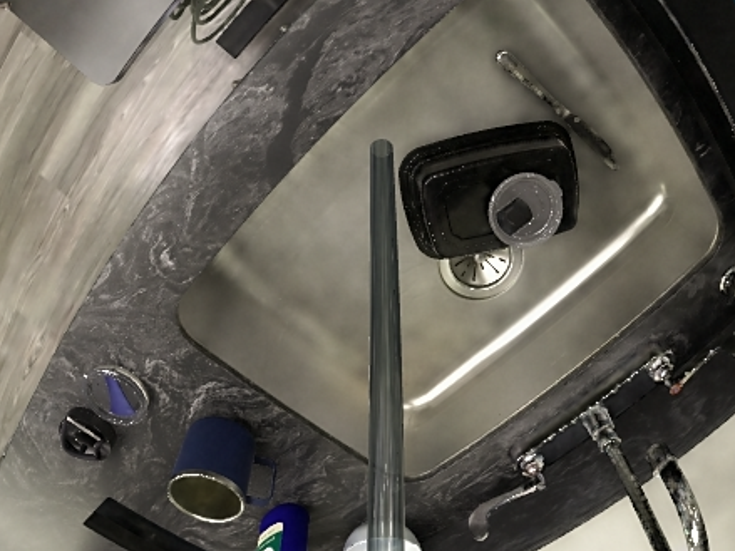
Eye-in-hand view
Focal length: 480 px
The distance from the camera to the blue travel mug at (210,461) is 46.7 centimeters.
Seen from the camera, of the tap lever handle at (483,530) and the straw at (382,417) the further one is the tap lever handle.
Measured from the camera, the point at (327,233) is 59.7 centimeters away.
The real-world distance between the tap lever handle at (483,530) and the straw at (382,417) is approximately 47.6 centimeters.
The vector from the blue travel mug at (210,461) to the point at (347,530) has a length of 29.6 centimeters.
The estimated depth of the point at (47,97) from the camera is 114.5 centimeters.
